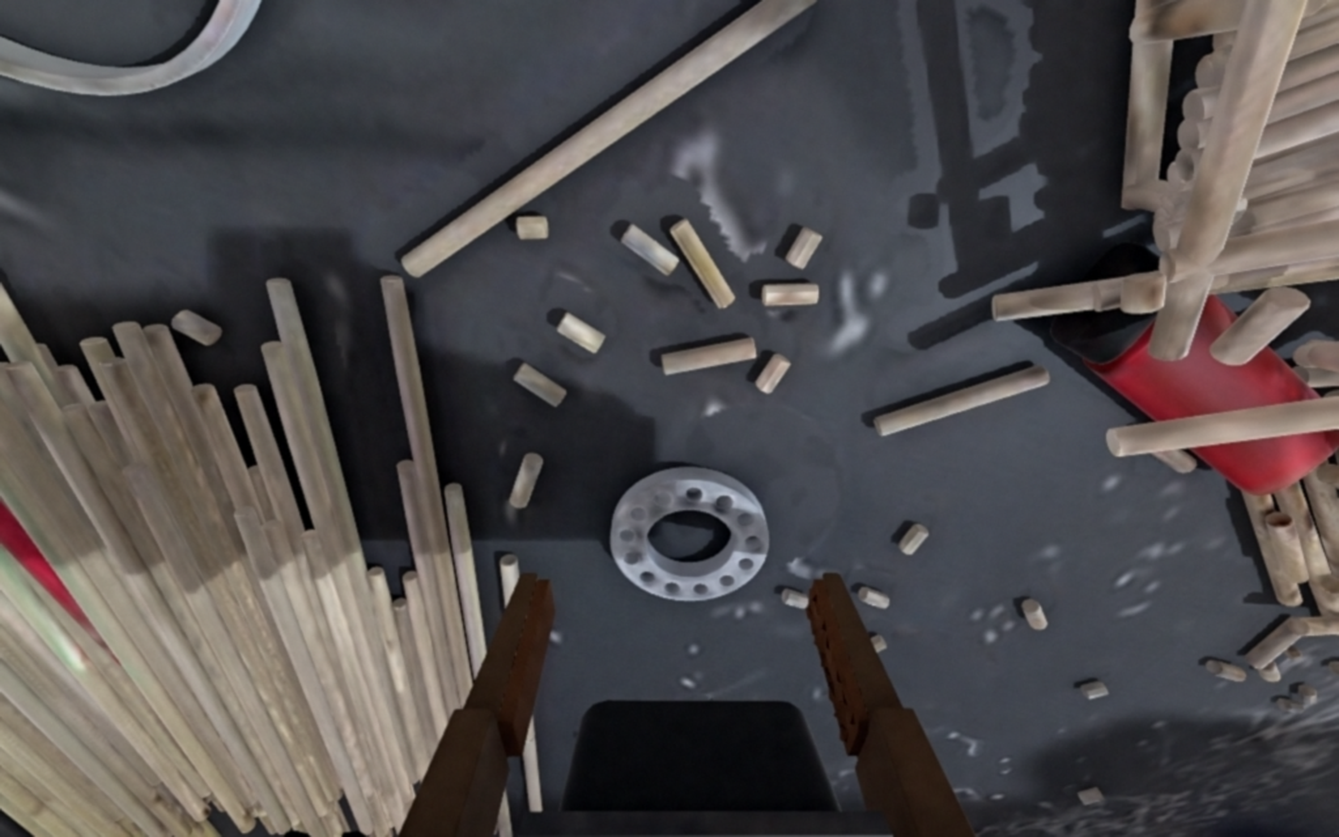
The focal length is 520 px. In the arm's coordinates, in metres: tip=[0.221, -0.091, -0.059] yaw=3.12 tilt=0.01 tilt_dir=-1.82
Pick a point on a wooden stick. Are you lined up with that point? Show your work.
Wooden stick: pixel (16, 373)
Spot straight below the gripper: (678, 529)
Gap right in the picture: about -0.142 m
Gap up in the picture: about 0.055 m
Picture right, in the arm's axes = (cos(yaw), sin(yaw)) = (cos(3.12), sin(3.12)) = (-1.000, 0.022)
Picture up, in the arm's axes = (-sin(yaw), cos(yaw)) = (-0.022, -1.000)
Move = gap right * picture right + gap up * picture up = -0.142 * (-1.000, 0.022) + 0.055 * (-0.022, -1.000) = (0.141, -0.058) m
Goal = tip + move = (0.221, -0.091) + (0.141, -0.058) = (0.362, -0.149) m
Distance to move = sqrt(0.141^2 + (-0.058)^2) = 0.152 m
Lined up (within 0.02 m)? 0.152 >= 0.02, so no
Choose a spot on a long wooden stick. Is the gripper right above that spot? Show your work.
Long wooden stick: pixel (502, 204)
Spot straight below the gripper: (678, 529)
Gap right in the picture: about -0.035 m
Gap up in the picture: about 0.087 m
Picture right, in the arm's axes = (cos(yaw), sin(yaw)) = (cos(3.12), sin(3.12)) = (-1.000, 0.022)
Picture up, in the arm's axes = (-sin(yaw), cos(yaw)) = (-0.022, -1.000)
Move = gap right * picture right + gap up * picture up = -0.035 * (-1.000, 0.022) + 0.087 * (-0.022, -1.000) = (0.033, -0.088) m
Goal = tip + move = (0.221, -0.091) + (0.033, -0.088) = (0.254, -0.179) m
Distance to move = sqrt(0.033^2 + (-0.088)^2) = 0.094 m
Lined up (within 0.02 m)? 0.094 >= 0.02, so no
